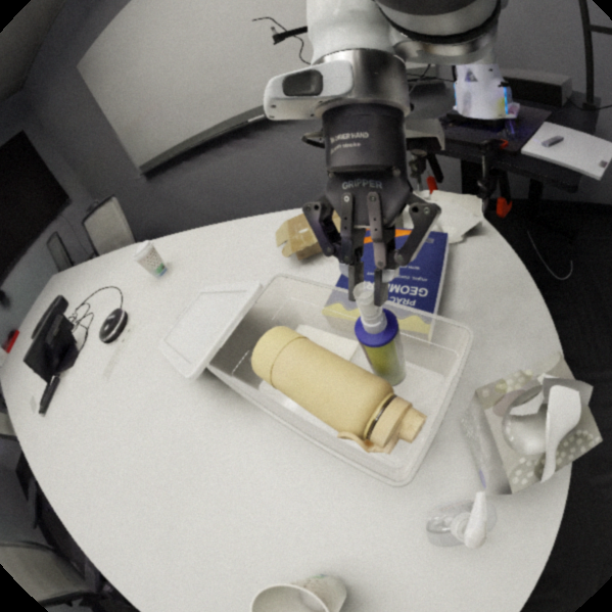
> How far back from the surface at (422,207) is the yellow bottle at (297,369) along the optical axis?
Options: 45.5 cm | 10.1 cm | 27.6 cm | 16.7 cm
16.7 cm
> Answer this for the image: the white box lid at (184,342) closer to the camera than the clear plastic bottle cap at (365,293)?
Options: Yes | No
No
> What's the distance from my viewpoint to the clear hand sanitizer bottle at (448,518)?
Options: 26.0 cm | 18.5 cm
18.5 cm
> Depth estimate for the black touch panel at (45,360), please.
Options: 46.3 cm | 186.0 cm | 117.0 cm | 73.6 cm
73.6 cm
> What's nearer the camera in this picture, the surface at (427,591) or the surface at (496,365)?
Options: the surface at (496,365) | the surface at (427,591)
the surface at (427,591)
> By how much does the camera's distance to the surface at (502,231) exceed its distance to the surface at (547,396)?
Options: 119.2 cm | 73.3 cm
119.2 cm
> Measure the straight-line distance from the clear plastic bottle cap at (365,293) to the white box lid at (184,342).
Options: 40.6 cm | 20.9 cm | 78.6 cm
40.6 cm
